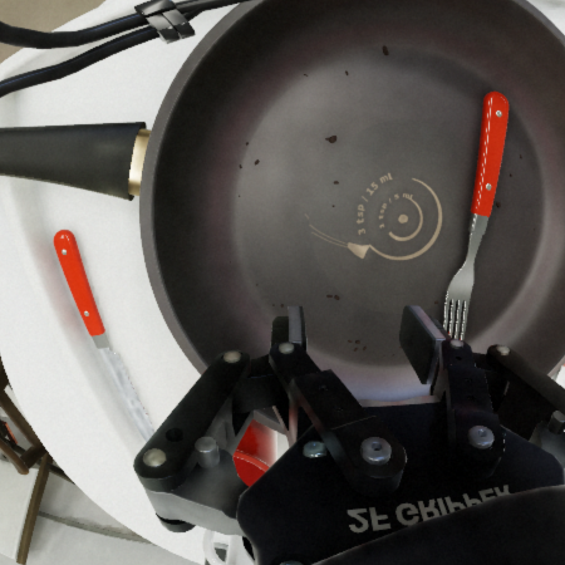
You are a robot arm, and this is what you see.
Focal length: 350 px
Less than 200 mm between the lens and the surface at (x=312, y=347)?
no
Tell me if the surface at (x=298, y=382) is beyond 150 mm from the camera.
no
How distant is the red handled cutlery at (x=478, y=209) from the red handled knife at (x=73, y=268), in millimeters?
289 mm
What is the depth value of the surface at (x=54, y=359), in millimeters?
274 mm
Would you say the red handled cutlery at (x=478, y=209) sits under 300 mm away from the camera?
yes
